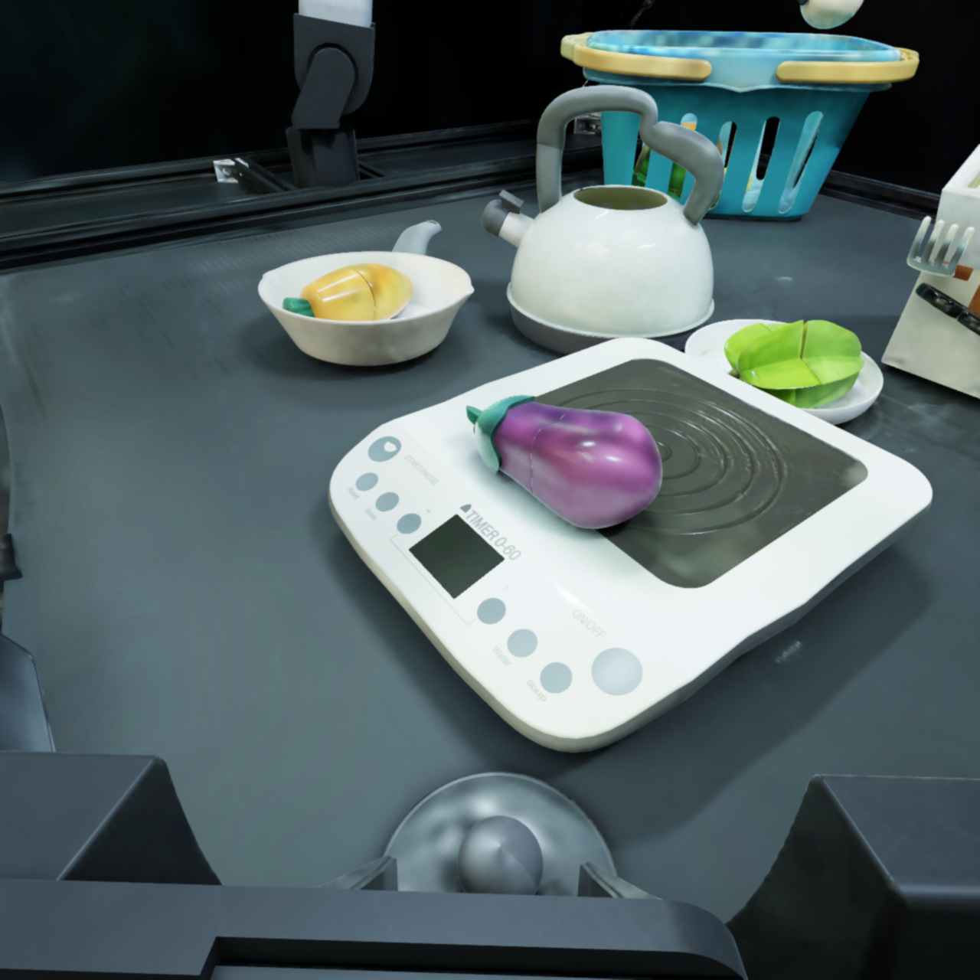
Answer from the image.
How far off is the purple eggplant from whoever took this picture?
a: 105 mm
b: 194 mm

b: 194 mm

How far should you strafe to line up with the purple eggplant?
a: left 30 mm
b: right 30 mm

b: right 30 mm

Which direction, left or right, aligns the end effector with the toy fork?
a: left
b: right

b: right

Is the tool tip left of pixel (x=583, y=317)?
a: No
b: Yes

b: Yes

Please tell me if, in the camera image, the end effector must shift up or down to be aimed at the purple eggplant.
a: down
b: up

b: up

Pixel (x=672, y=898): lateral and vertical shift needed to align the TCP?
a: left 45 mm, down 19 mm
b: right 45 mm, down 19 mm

b: right 45 mm, down 19 mm

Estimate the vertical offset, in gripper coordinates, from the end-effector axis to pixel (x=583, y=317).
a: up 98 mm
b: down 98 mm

a: up 98 mm

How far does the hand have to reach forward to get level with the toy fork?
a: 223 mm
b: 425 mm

a: 223 mm

